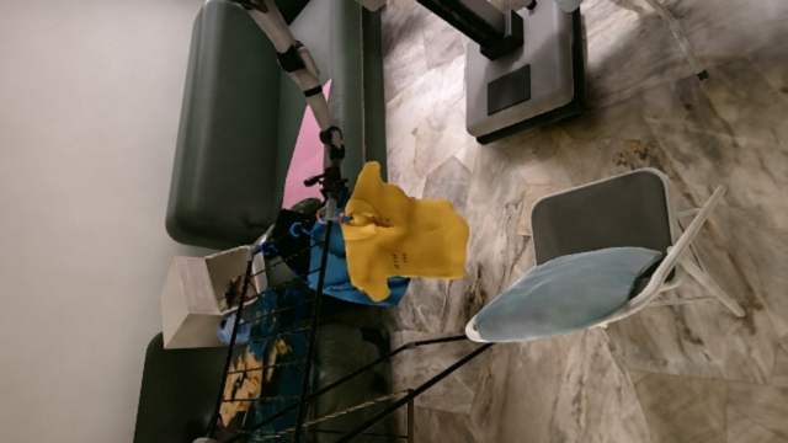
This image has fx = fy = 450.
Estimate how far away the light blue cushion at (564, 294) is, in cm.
83.6
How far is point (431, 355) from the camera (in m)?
2.07
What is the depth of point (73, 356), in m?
2.23
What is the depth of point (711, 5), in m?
1.46
